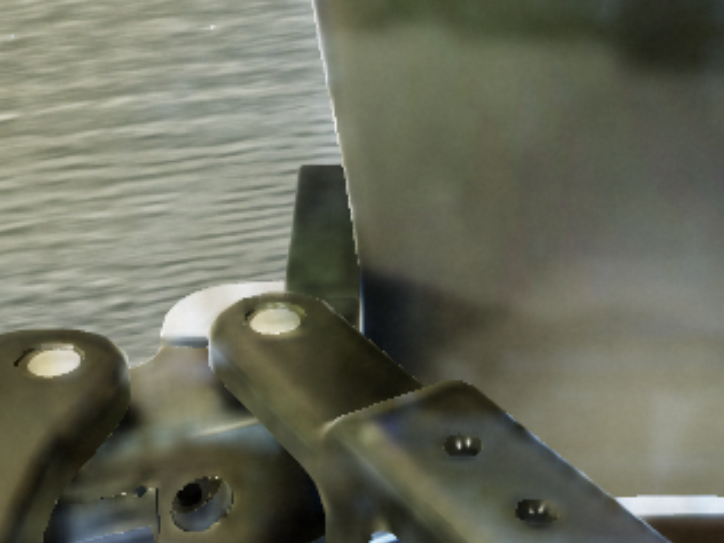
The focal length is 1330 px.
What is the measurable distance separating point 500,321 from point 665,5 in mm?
35

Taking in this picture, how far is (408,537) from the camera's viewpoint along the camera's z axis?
91mm

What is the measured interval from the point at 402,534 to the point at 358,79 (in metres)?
0.05

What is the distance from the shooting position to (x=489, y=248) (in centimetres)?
12.9

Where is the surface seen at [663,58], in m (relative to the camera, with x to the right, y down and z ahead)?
(0.027, -0.019, 0.118)

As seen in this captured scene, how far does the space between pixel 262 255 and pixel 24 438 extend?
34.6cm

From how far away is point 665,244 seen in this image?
12.6 centimetres

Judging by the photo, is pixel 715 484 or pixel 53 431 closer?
pixel 53 431

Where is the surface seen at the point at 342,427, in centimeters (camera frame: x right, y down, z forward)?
(-0.1, 1.1, 9.7)

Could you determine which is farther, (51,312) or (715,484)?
(51,312)

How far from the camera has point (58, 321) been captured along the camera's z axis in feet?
1.51

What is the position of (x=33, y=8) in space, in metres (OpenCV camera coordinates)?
(-0.098, -0.079, 0.407)

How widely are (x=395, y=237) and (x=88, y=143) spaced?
31.2 centimetres

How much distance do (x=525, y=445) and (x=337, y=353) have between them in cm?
2.4

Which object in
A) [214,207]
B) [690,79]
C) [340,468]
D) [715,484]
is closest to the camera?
[340,468]

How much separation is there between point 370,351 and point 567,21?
0.113 ft

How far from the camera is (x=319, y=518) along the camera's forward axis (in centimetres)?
12.3

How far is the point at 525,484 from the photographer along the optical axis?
8.9 cm

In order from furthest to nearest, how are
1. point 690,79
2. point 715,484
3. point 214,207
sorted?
point 214,207, point 715,484, point 690,79

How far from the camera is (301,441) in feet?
0.34

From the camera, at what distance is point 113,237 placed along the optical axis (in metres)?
0.44

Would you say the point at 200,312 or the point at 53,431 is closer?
the point at 53,431

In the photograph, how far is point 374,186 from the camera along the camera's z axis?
12.9 centimetres
